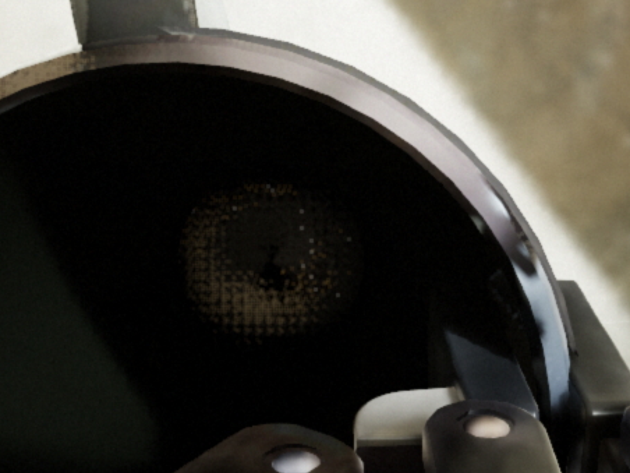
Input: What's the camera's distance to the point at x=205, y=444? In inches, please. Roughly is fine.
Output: 10 inches.
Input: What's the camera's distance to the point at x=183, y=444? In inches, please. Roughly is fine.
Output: 10 inches.
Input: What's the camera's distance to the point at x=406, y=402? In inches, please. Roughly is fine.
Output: 6 inches.
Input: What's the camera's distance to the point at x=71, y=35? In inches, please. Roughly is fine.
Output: 17 inches.
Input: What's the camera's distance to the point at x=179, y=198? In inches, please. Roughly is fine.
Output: 11 inches.
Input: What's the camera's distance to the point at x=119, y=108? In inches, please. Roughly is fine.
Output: 7 inches.
